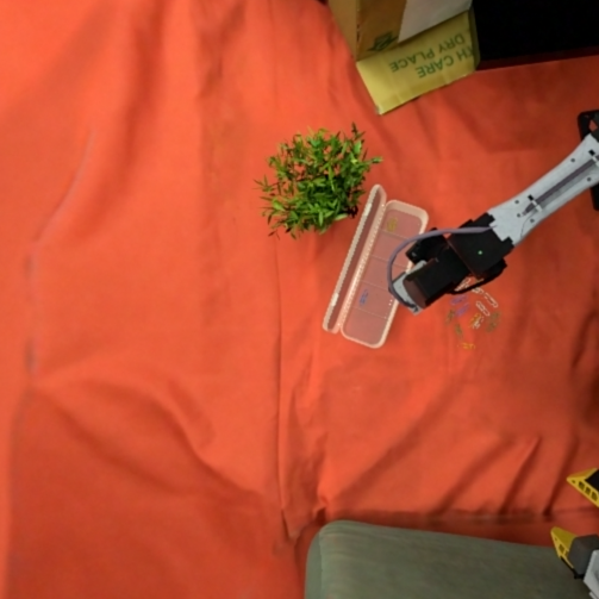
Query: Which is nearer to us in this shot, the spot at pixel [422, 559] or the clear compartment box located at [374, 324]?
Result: the spot at pixel [422, 559]
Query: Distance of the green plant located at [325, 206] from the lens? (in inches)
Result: approx. 41.4 inches
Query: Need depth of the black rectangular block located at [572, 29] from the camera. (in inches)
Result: approx. 45.3 inches
